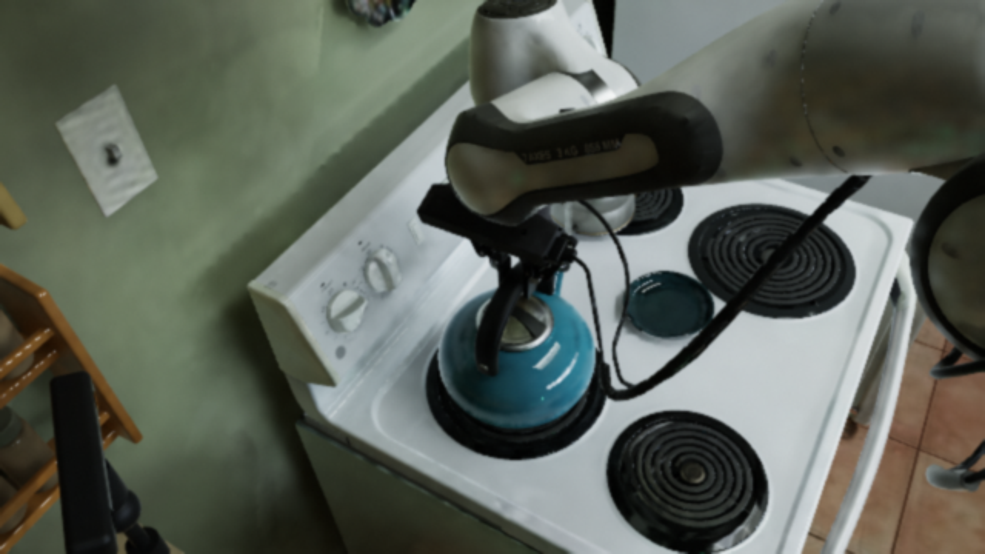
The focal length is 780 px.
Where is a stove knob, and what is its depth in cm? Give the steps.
Pixel: (379, 280)
Edge pixels: (374, 252), (388, 290)
Size in the image = sqrt((388 - 374)^2 + (290 - 252)^2) = 40 px
True size ≈ 5.2 cm
Distance from the camera = focal length * true size / size in the image = 780 * 5.2 / 40 = 101.4 cm
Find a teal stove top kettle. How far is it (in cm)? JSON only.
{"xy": [527, 400], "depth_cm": 91.5}
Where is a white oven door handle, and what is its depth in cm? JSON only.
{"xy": [876, 440], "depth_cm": 103.8}
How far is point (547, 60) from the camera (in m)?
0.641
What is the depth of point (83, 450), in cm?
59.9
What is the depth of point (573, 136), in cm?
51.2
